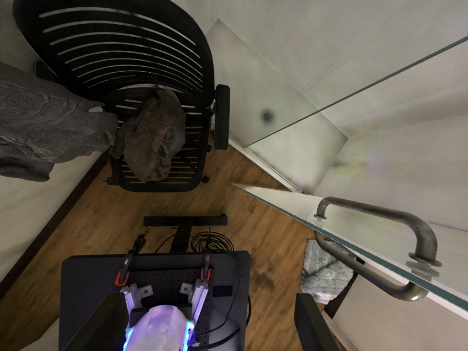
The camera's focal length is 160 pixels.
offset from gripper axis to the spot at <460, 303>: Right: 22 centimeters, down: 6 centimeters
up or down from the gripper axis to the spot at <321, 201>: Down
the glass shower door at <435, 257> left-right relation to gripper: Right
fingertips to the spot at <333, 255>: 37 centimeters
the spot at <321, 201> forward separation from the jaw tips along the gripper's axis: 31 centimeters
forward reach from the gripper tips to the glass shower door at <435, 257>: 11 centimeters
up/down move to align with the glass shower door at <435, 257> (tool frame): Down: 7 centimeters
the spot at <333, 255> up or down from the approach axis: Down
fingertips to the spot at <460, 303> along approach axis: 4 centimeters
